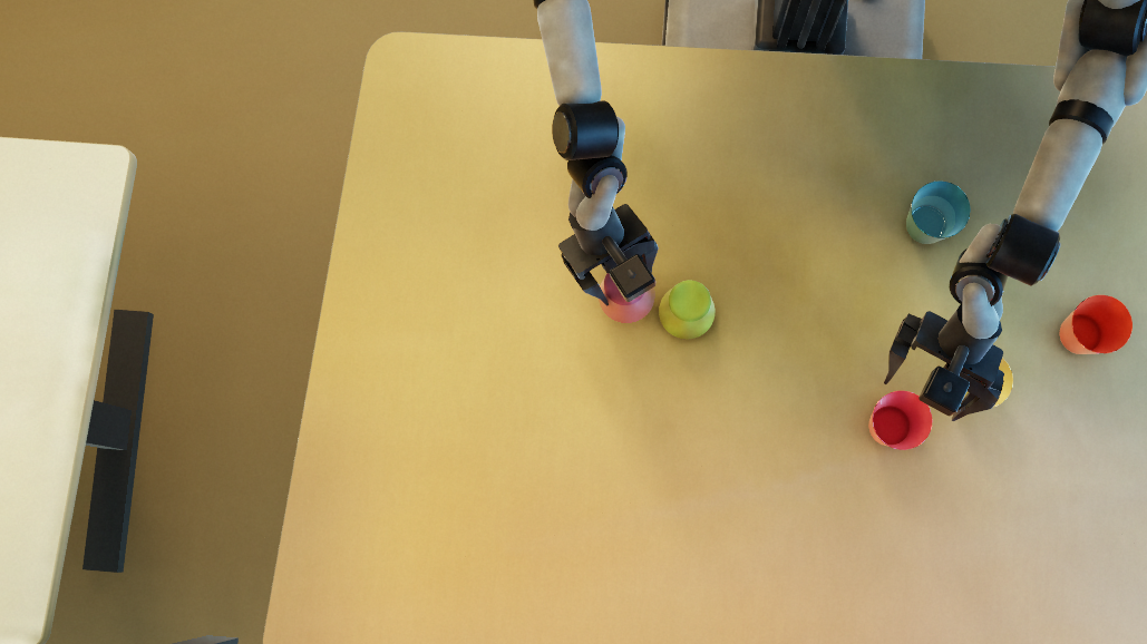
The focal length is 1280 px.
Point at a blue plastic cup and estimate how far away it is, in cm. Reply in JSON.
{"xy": [936, 212], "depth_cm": 169.8}
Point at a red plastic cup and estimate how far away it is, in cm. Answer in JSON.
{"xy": [1115, 325], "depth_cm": 166.5}
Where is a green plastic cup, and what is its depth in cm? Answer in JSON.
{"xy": [694, 320], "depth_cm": 165.4}
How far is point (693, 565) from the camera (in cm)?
169.7
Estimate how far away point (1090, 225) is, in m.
1.725
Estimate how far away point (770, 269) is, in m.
1.739
